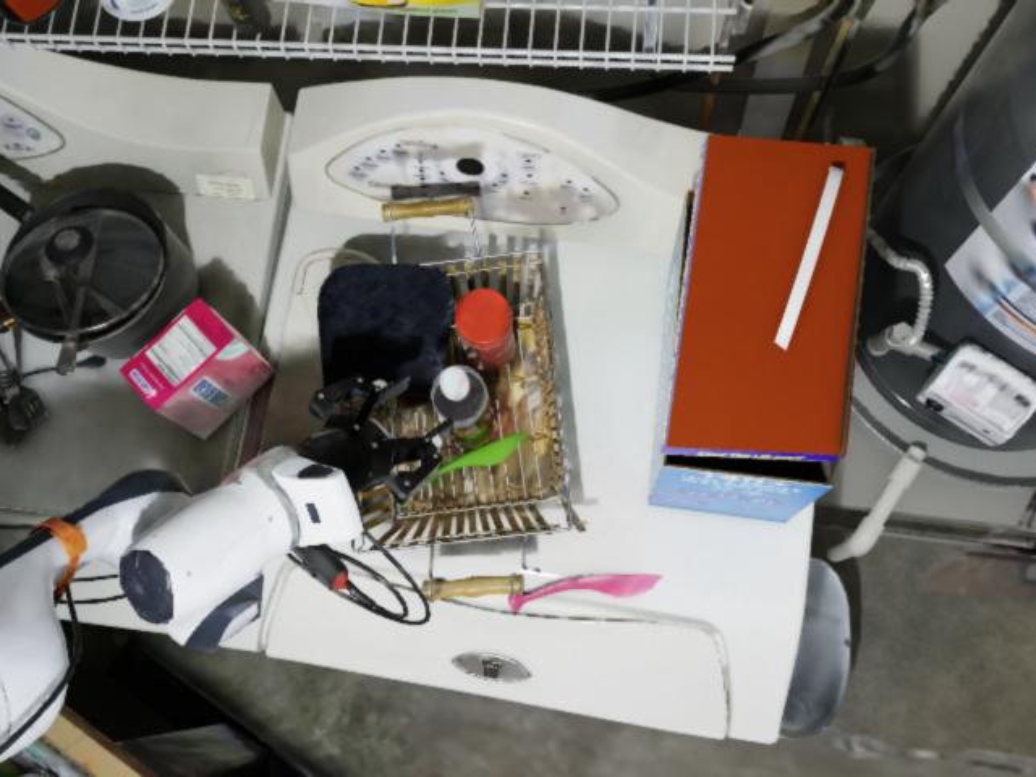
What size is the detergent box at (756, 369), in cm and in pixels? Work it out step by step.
Real size ≈ 40.2 cm
Opposite edges: (742, 517), (778, 141)
Apparent size = √((778 − 742)² + (517 − 141)²) = 378 px
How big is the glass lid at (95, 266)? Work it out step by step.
Real size ≈ 18.6 cm
Opposite edges: (1, 298), (161, 245)
Apparent size = √((161 − 1)² + (298 − 245)²) = 169 px
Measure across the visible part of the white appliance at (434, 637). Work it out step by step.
Real size ≈ 53.9 cm
Opposite edges: (275, 611), (725, 686)
Apparent size = √((725 − 275)² + (686 − 611)²) = 456 px
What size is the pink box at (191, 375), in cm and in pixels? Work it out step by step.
Real size ≈ 12.6 cm
Opposite edges: (155, 410), (238, 332)
Apparent size = √((238 − 155)² + (410 − 332)²) = 114 px
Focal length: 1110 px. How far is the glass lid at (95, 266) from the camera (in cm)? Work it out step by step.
Depth = focal length × real size / apparent size = 1110 × 18.6 / 169 = 122.2 cm
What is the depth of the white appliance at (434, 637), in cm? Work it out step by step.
Depth = focal length × real size / apparent size = 1110 × 53.9 / 456 = 131.2 cm
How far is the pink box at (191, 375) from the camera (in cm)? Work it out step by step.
Depth = focal length × real size / apparent size = 1110 × 12.6 / 114 = 122.7 cm
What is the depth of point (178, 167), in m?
1.413
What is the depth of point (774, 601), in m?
1.256
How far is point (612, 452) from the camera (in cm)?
131.2
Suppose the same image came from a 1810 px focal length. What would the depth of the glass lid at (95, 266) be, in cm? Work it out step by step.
Depth = focal length × real size / apparent size = 1810 × 18.6 / 169 = 199.2 cm
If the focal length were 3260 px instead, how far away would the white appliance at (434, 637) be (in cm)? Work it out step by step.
Depth = focal length × real size / apparent size = 3260 × 53.9 / 456 = 385.3 cm
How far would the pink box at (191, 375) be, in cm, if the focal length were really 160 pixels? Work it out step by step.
Depth = focal length × real size / apparent size = 160 × 12.6 / 114 = 17.7 cm
